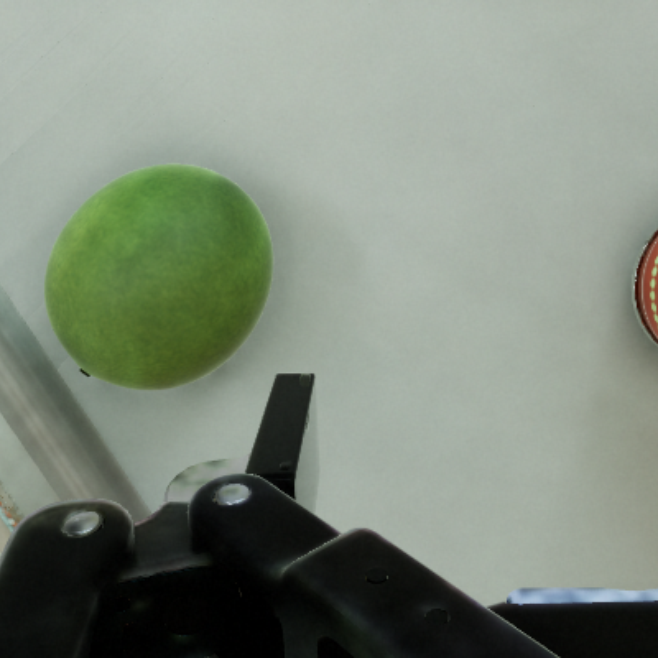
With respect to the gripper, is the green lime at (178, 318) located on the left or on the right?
left
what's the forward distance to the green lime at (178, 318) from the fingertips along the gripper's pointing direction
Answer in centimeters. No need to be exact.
5
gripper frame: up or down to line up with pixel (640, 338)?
down
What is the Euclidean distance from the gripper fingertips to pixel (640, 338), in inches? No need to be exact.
6
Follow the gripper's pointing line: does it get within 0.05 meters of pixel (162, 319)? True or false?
False
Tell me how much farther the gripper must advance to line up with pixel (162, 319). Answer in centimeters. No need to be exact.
4
